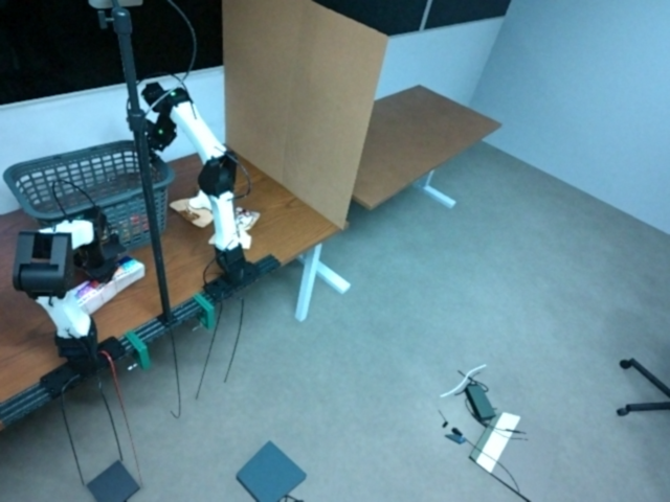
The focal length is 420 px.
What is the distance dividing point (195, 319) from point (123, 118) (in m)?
1.050

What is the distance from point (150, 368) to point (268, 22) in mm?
1592

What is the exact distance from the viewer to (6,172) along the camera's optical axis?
1.268 metres

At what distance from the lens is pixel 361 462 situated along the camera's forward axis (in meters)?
1.836

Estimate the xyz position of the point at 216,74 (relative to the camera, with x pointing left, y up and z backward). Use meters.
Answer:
(0.527, 0.782, -1.861)

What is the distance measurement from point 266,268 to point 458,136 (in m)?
1.754

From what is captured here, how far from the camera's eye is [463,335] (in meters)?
2.466

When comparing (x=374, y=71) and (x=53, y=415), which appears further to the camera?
(x=53, y=415)

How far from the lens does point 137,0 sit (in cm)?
73.1

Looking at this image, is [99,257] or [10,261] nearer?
[99,257]

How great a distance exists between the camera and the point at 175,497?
5.305 ft

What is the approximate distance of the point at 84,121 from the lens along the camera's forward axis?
1549 millimetres

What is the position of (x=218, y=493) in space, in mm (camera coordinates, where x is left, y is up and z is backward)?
(460, -955, -1653)

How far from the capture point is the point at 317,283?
8.375 ft

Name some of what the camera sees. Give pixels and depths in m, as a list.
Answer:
- blue grey plastic basket (108, 205): 1.288 m

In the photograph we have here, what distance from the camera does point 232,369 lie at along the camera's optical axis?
2.044 meters

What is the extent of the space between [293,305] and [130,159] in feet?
3.702

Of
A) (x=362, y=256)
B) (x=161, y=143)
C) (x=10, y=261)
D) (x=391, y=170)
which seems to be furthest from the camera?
(x=362, y=256)
